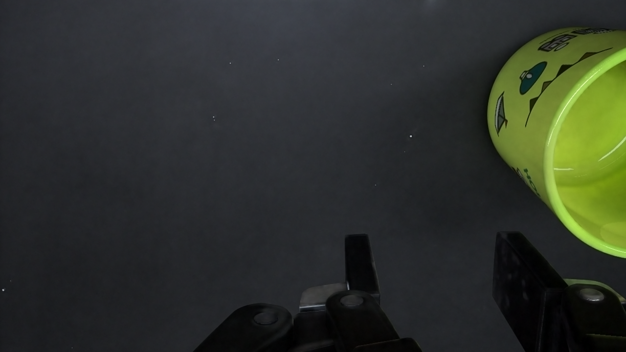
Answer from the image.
In the real scene, the spot at pixel x=240, y=13 and the spot at pixel x=204, y=157 are separated by 81 mm, point to point.
In camera coordinates, the spot at pixel x=437, y=10 has a depth of 293 mm.
From the viewpoint of this photo, the spot at pixel x=204, y=157 is 322 mm away.
The spot at pixel x=117, y=10 sits 300 mm from the camera.
The camera is separated from the spot at pixel x=482, y=292 by 339 mm.
The spot at pixel x=240, y=13 is at a depth of 298 mm.
The segment joining the spot at pixel x=117, y=10 and the spot at pixel x=257, y=112 has a length of 90 mm.
